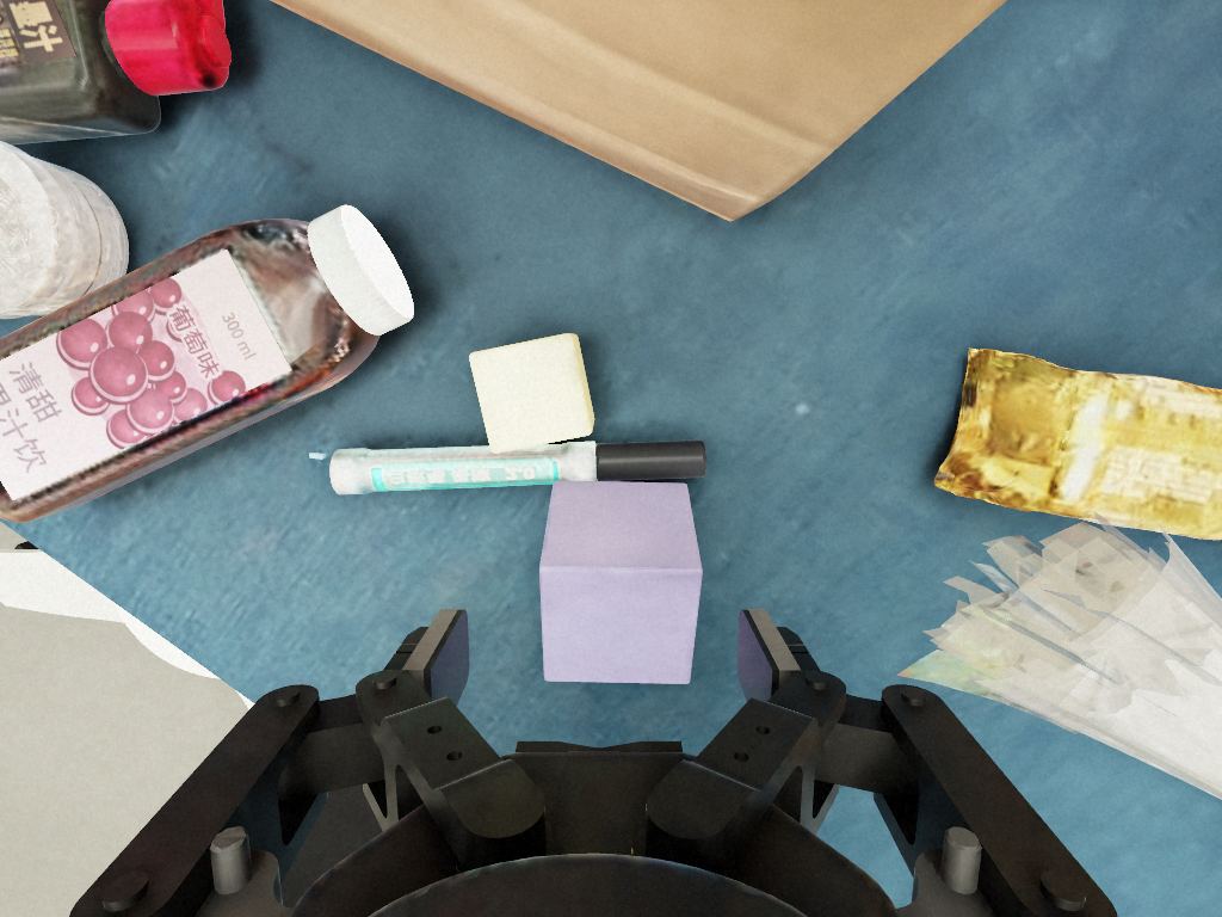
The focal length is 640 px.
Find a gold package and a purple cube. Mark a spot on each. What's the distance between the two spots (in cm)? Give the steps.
Gold package: at (1102, 439), depth ≈ 20.5 cm
Purple cube: at (623, 534), depth ≈ 20.9 cm
Difference in the image plane ≈ 15.5 cm
Depth difference = 20.9 − 20.5 = 0.4 cm
Total distance = √(difference in the image plane² + depth difference²) = √(15.5² + 0.4²) = 15.5 cm
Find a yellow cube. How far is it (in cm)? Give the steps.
Location: (513, 410)
Edge pixels: (479, 404), (587, 382)
Apparent size = √((587 − 479)² + (404 − 382)²) = 110 px
Actual size ≈ 3.8 cm
Depth = focal length × actual size / apparent size = 640 × 3.8 / 110 = 22.1 cm
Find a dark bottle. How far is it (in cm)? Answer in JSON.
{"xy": [248, 313], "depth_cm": 20.4}
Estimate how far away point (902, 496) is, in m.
0.26
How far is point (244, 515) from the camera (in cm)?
25.9
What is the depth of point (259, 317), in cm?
20.4
